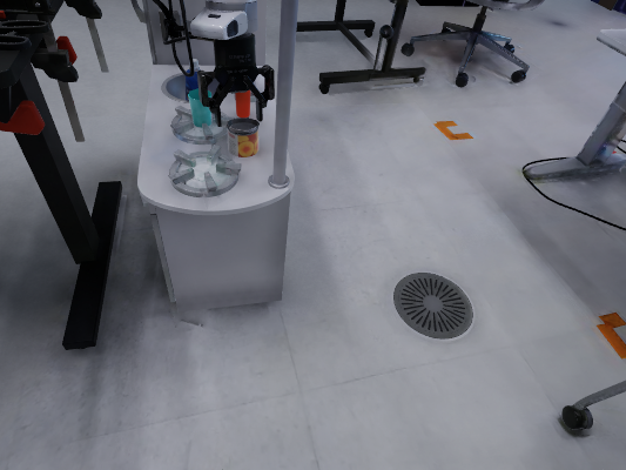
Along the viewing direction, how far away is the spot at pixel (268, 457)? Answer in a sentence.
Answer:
From the lens, the spot at pixel (268, 457) is about 90.2 centimetres away.
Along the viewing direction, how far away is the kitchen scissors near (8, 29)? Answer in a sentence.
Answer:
From the lens, the kitchen scissors near (8, 29) are about 60.6 centimetres away.
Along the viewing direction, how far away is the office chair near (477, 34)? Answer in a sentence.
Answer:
From the lens, the office chair near (477, 34) is about 231.3 centimetres away.
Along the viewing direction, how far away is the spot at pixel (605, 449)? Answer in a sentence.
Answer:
From the lens, the spot at pixel (605, 449) is about 98.4 centimetres away.
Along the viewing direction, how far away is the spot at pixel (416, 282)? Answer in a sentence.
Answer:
From the lens, the spot at pixel (416, 282) is about 127.6 centimetres away.
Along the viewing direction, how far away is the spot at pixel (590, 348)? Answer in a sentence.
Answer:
From the lens, the spot at pixel (590, 348) is about 117.3 centimetres away.
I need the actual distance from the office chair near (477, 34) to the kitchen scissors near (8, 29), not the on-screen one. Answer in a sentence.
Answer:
Measured point to point, the office chair near (477, 34) and the kitchen scissors near (8, 29) are 230.4 centimetres apart.
